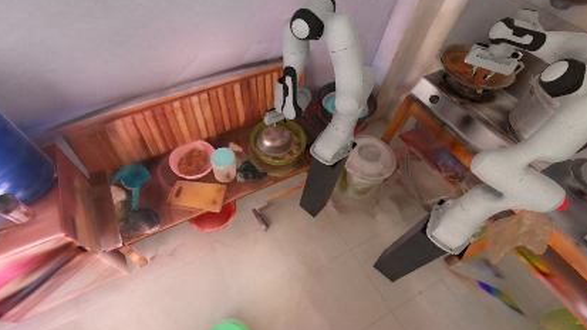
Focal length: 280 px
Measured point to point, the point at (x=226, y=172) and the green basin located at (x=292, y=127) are 2 feet apart.
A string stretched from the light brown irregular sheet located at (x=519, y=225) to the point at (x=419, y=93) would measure 3 feet.
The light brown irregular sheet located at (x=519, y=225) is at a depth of 5 feet.
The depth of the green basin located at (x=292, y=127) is 6 feet.
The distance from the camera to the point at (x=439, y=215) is 4 feet.
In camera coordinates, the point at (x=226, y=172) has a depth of 5 feet.
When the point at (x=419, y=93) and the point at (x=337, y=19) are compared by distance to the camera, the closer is the point at (x=337, y=19).
